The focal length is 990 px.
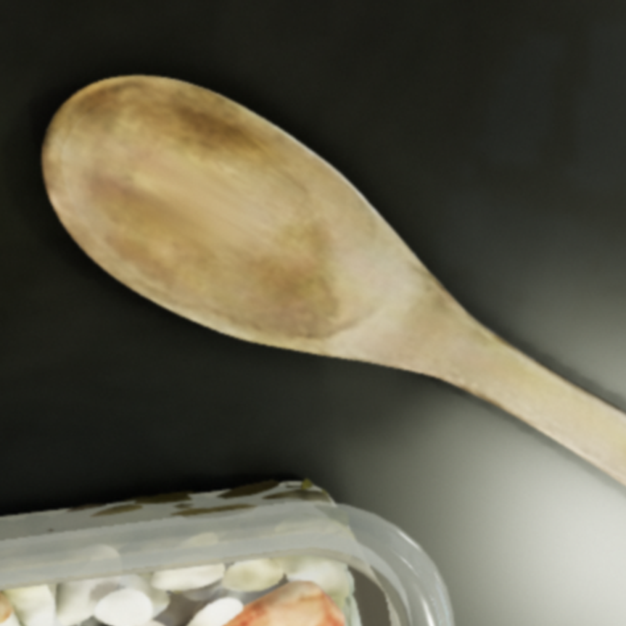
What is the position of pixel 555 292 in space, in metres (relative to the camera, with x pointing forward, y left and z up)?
(0.219, -0.054, 0.005)

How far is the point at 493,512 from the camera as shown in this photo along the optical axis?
23.3cm

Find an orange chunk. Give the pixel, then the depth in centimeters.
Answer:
(282, 625), 20.2 centimeters

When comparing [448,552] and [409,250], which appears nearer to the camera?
[409,250]

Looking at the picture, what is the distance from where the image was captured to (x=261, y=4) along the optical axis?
0.20 m

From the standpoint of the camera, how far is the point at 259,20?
20.5 centimetres

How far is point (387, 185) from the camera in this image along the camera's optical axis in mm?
213

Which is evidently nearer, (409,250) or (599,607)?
(409,250)

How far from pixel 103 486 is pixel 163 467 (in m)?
0.01

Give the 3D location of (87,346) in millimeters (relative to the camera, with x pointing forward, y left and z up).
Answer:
(224, 51, -8)

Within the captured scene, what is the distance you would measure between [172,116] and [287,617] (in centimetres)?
10.4

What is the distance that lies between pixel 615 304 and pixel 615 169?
0.03 m

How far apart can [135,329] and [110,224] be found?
2.9 cm

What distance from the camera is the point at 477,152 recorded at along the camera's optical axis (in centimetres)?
21.1

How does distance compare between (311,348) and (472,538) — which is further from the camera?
(472,538)

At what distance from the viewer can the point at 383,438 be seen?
9.00 inches

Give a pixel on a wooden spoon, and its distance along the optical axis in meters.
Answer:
(153, 152), 0.203 meters

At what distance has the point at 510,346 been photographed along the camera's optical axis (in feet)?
0.70

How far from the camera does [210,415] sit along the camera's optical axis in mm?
228
